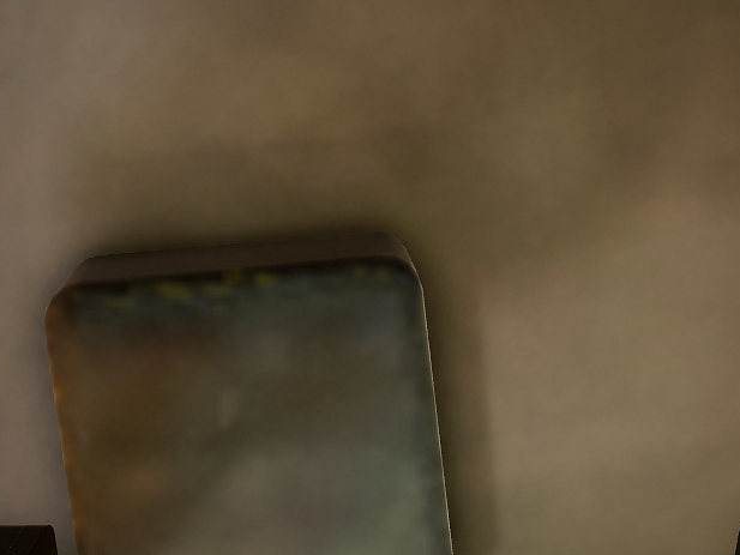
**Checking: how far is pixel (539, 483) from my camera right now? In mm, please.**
127

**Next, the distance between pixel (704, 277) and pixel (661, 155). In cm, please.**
2.0

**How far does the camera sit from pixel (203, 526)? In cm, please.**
10.7

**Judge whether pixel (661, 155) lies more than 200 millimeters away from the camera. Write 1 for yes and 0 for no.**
0

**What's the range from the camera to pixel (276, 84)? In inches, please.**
4.1

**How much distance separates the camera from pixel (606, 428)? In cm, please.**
12.5

